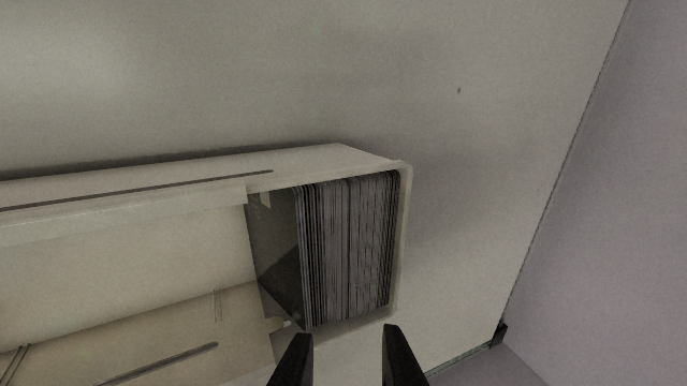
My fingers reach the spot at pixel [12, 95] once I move 12.4 cm to the left, 7.8 cm up and 4.6 cm forward.
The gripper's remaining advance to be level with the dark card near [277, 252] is 5.1 cm.
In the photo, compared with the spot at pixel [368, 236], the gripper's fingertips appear lower.
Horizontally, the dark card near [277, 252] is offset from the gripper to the left.
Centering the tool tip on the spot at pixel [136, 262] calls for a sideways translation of 10.7 cm to the left.
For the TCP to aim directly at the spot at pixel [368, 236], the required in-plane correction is 1.4 cm to the right and 1.3 cm up.
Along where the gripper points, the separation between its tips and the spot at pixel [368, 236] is 4.7 cm.
